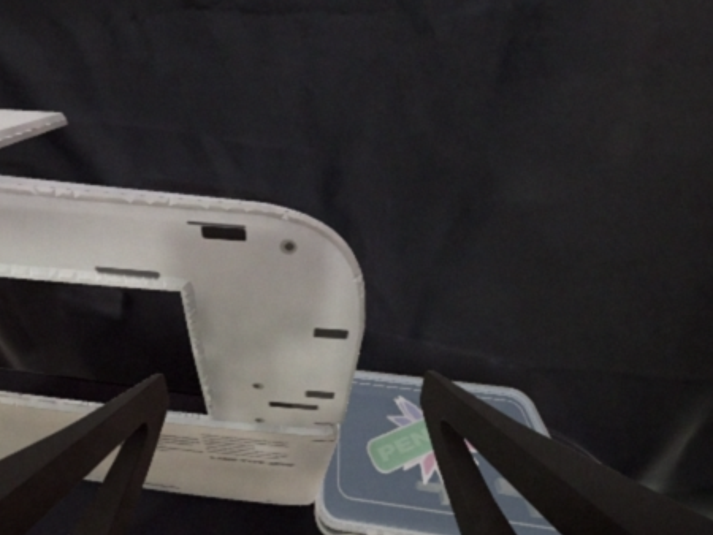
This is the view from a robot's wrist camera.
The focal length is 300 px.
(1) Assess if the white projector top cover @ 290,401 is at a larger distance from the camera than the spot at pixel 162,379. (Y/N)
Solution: Y.
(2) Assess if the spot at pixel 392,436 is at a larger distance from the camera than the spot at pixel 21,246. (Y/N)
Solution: Y.
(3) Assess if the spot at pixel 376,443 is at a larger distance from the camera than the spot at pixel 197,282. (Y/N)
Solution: Y.
